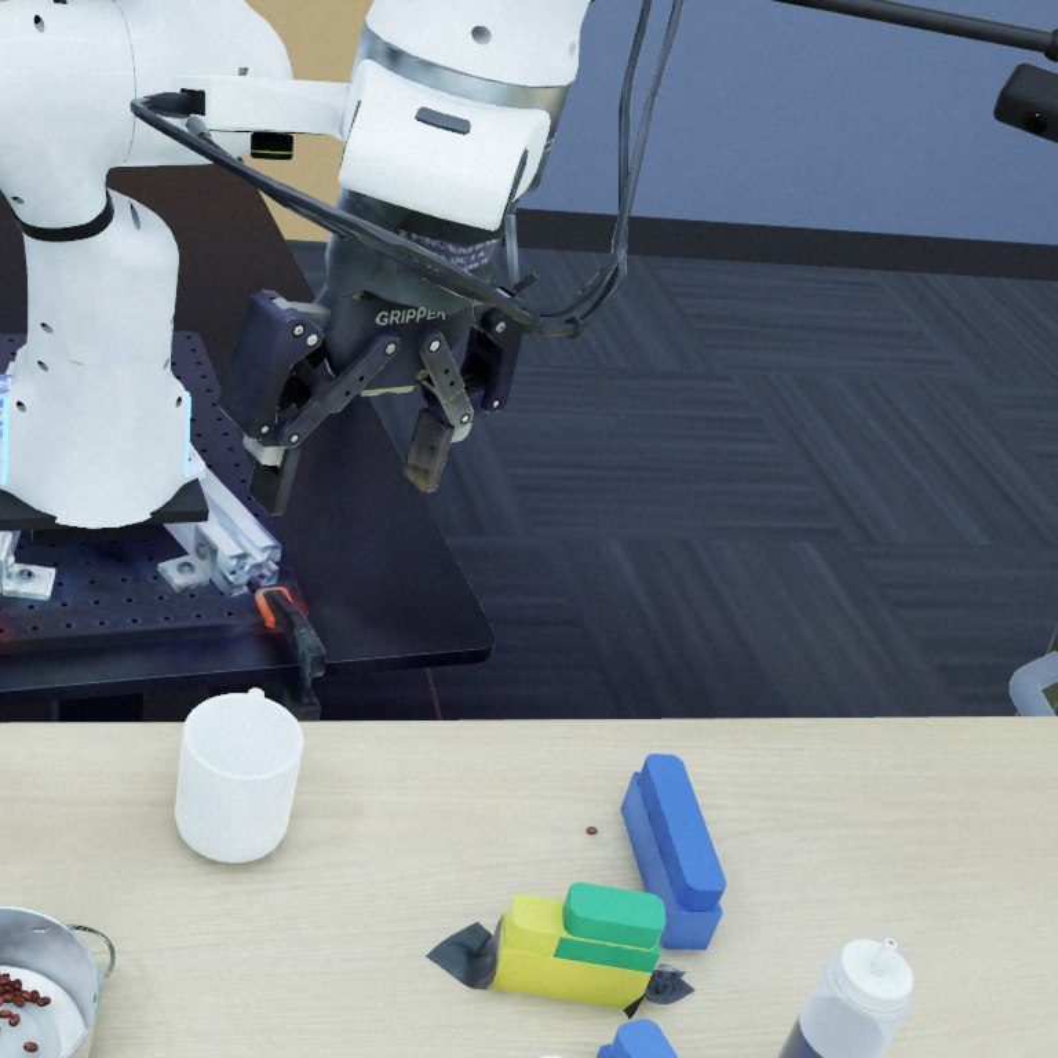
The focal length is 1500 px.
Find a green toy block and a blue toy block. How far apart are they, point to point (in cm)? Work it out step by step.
Green toy block: at (637, 925), depth ≈ 91.2 cm
Blue toy block: at (657, 834), depth ≈ 102.7 cm
Difference in the image plane ≈ 4.8 cm
Depth difference = 102.7 - 91.2 = 11.5 cm
Total distance = √(difference in the image plane² + depth difference²) = √(4.8² + 11.5²) = 12.5 cm
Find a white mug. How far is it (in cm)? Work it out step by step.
Location: (248, 758)
Edges: (230, 862), (247, 694)
Span in pixels = √((247 - 230)² + (862 - 694)²) = 169 px
True span ≈ 11.0 cm
Depth = focal length · true span / span in pixels = 1500 · 11.0 / 169 = 97.6 cm
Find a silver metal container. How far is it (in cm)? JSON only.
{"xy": [14, 942], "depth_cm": 89.6}
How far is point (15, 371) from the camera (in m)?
1.194
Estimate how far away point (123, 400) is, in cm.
113.6
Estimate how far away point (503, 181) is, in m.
0.553
